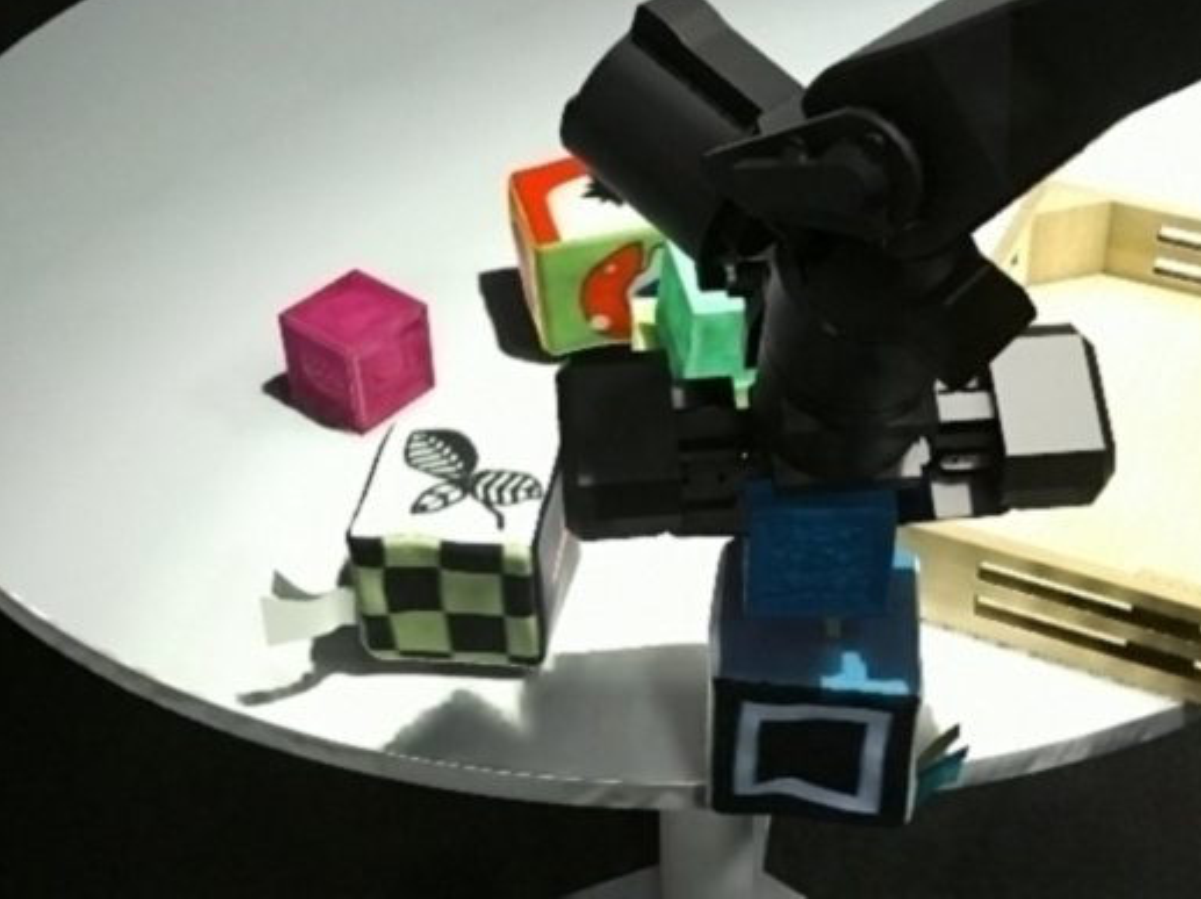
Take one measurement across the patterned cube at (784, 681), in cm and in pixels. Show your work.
Actual size ≈ 8.0 cm
Edge pixels: (708, 677), (924, 690)
Apparent size = √((924 - 708)² + (690 - 677)²) = 216 px
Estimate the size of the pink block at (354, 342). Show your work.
Actual size ≈ 7.4 cm
Edge pixels: (322, 288), (397, 413)
Apparent size = √((397 - 322)² + (413 - 288)²) = 146 px
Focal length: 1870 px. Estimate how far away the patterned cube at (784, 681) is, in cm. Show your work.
Distance from the camera = focal length · actual size / apparent size = 1870 · 8.0 / 216 = 69.3 cm
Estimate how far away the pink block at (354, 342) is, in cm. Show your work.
Distance from the camera = focal length · actual size / apparent size = 1870 · 7.4 / 146 = 94.8 cm
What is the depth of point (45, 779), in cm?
172.7
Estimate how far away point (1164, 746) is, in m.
1.737
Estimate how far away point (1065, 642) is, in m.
0.800
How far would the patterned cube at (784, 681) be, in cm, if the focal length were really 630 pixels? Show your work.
Distance from the camera = focal length · actual size / apparent size = 630 · 8.0 / 216 = 23.3 cm
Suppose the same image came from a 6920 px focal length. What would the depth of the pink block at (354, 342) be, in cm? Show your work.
Distance from the camera = focal length · actual size / apparent size = 6920 · 7.4 / 146 = 350.7 cm
